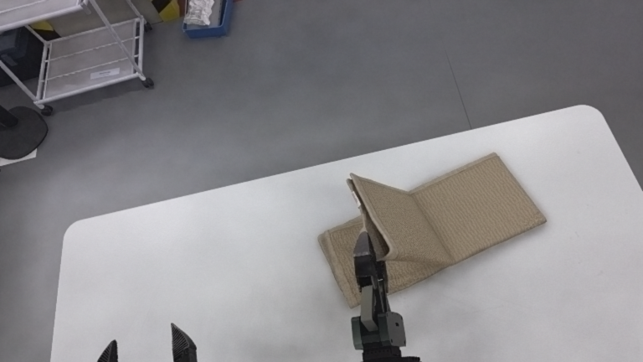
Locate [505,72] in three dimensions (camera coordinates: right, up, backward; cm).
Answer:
(75.4, 44.5, -202.8)

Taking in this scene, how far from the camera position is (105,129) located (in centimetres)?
232.0

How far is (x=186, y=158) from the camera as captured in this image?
2147 mm

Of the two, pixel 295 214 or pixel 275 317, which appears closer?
pixel 275 317

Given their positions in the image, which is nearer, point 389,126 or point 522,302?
point 522,302

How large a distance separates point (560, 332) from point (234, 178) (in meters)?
1.464

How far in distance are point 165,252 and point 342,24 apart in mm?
1620

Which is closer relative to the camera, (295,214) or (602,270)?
(602,270)

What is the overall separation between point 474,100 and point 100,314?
157.4 centimetres

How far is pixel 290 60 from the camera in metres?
2.290

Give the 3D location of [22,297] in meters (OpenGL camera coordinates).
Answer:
(-1.203, -0.469, -1.988)

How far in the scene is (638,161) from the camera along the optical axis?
1.748 meters

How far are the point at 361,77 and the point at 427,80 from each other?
285 mm

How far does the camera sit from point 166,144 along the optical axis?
220.6 cm

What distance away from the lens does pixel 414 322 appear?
2.904 feet

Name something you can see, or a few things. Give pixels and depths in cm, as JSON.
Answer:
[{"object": "long beige towel", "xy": [458, 212], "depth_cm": 93.2}, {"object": "crumpled white wrapping", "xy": [199, 12], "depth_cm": 243.0}, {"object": "rack", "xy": [113, 73], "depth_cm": 236.2}, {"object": "blue bin", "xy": [198, 33], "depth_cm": 243.8}]

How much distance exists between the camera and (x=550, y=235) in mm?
910

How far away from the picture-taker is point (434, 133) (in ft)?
6.437
